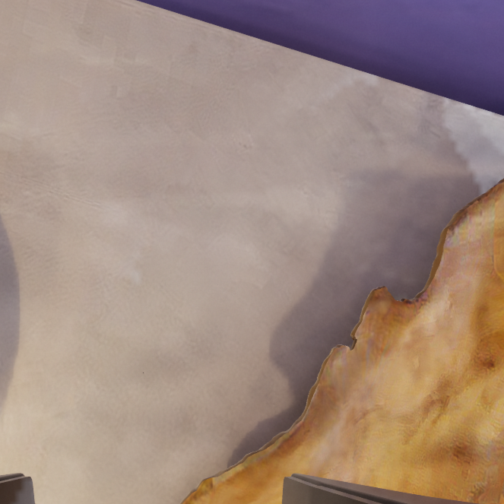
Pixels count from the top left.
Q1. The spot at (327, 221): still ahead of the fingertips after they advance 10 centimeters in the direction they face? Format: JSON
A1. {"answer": true}

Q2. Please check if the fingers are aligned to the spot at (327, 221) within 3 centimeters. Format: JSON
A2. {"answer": false}

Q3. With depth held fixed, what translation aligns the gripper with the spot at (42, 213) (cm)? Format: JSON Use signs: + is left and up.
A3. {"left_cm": 5.8, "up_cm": 0.9}

